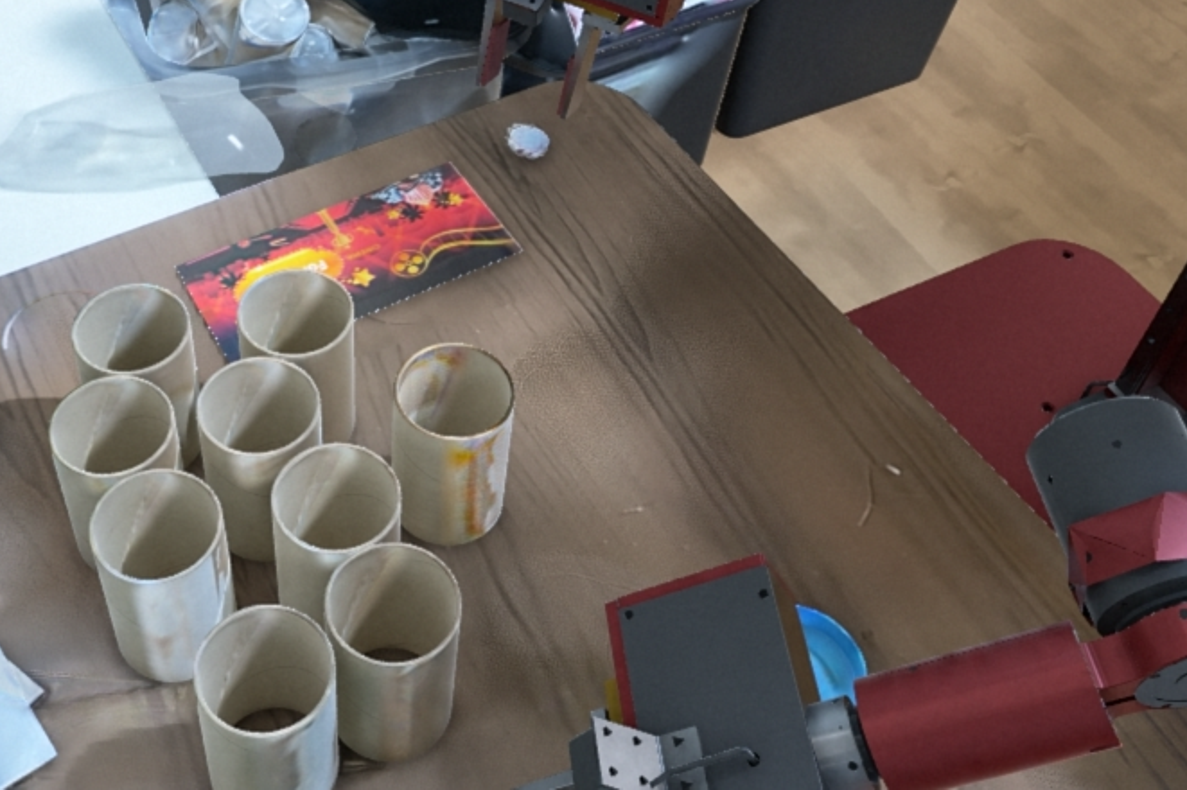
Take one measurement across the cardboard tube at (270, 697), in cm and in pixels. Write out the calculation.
True span ~ 5.9 cm
Edges: (195, 697), (335, 697)
Span in the image = 335 - 195 = 140 px
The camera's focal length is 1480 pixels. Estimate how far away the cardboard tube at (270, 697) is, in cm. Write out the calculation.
Distance = focal length * true span / span in the image = 1480 * 5.9 / 140 = 62.4 cm
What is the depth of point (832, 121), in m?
2.137
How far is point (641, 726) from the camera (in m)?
0.603
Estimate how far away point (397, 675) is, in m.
0.644
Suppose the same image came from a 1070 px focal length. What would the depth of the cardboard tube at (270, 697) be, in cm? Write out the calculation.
Distance = focal length * true span / span in the image = 1070 * 5.9 / 140 = 45.1 cm
